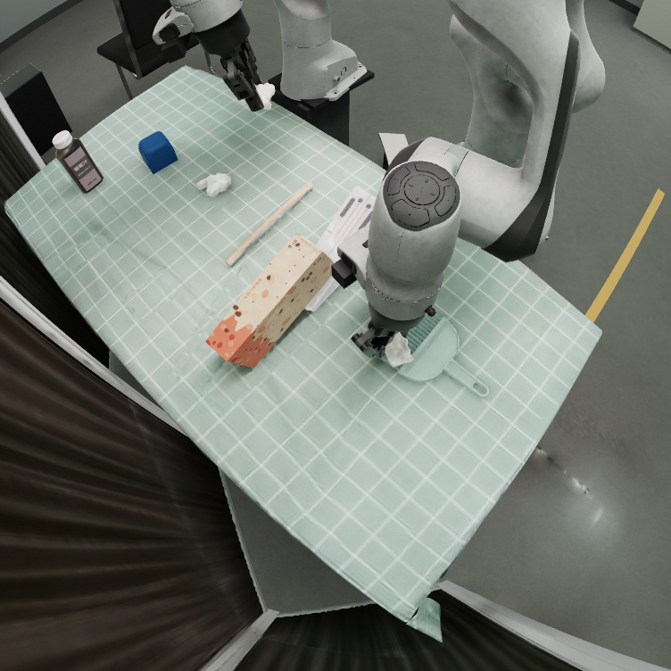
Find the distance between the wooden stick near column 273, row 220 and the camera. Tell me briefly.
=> Close to 82.4 centimeters.
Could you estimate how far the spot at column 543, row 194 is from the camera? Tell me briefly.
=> 40.4 centimeters, roughly.
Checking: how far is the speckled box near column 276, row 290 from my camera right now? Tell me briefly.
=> Close to 64.6 centimeters.
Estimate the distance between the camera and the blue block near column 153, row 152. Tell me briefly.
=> Close to 85.9 centimeters.
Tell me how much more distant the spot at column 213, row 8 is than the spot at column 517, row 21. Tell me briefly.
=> 18.4 centimeters.
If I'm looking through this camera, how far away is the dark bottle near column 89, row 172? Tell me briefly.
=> Estimated at 85.2 centimeters.
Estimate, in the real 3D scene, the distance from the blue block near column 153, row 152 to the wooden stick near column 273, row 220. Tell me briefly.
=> Estimated: 31.6 centimeters.
